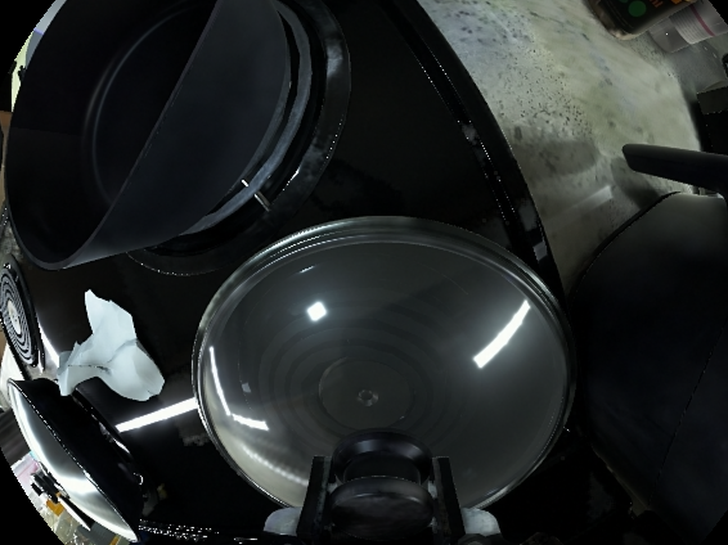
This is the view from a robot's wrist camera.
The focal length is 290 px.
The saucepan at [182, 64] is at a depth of 13.2 centimeters.
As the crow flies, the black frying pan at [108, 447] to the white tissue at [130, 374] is 15.5 centimeters.
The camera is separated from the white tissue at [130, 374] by 17.8 centimeters.
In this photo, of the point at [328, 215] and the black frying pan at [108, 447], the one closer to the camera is the point at [328, 215].
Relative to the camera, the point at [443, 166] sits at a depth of 15.5 centimeters.
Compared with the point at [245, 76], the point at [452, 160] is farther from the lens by 6.4 centimeters.
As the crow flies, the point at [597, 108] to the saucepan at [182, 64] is 34.7 centimeters.
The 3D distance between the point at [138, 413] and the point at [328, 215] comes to 28.0 centimeters.
